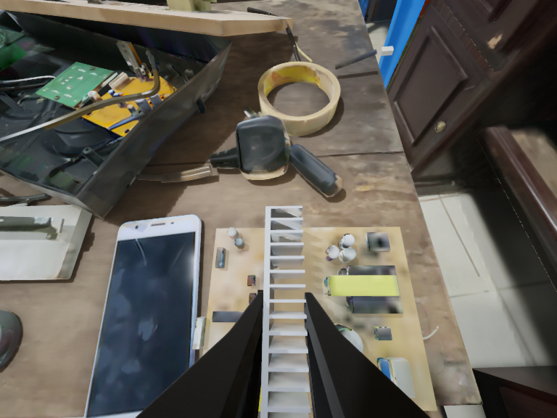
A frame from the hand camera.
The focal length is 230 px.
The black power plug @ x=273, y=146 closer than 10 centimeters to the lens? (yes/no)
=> No.
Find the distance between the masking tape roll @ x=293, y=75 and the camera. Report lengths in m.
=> About 0.260 meters from the camera.
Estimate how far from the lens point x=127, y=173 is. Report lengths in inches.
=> It's roughly 7.7 inches from the lens.
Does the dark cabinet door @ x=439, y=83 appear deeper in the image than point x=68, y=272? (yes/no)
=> Yes.
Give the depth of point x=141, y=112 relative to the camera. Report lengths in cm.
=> Somewhere near 21.4 centimeters.
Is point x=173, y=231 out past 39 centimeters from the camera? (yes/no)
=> No.
